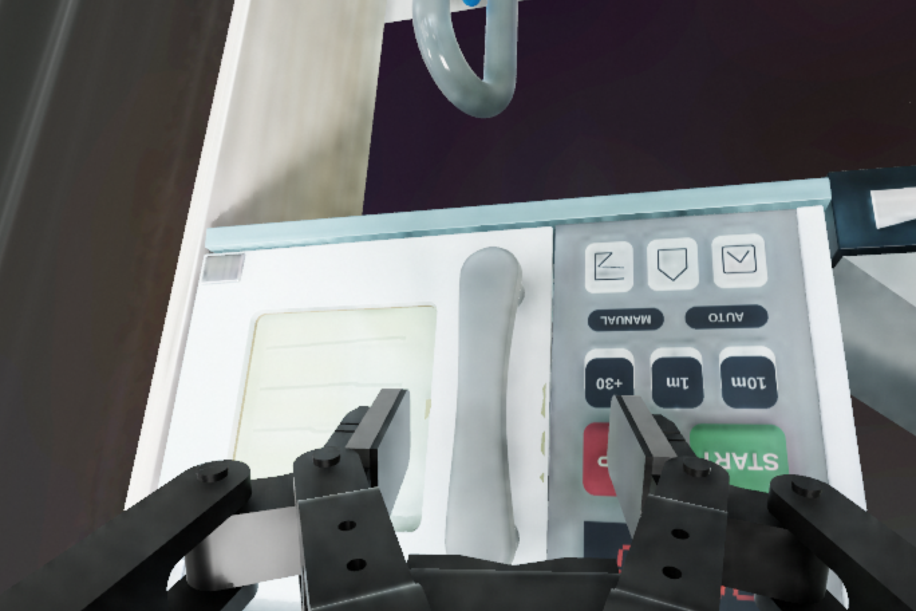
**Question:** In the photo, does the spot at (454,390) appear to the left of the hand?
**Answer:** Yes

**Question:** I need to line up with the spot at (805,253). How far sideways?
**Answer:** Right 3.7 inches

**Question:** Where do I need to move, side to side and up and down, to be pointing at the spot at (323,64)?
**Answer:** Left 4.2 inches, up 4.9 inches

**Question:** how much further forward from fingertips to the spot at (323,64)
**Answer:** 8.7 inches

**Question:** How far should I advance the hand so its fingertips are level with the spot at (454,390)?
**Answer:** 1.8 inches

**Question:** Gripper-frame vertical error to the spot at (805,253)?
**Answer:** Up 1.6 inches

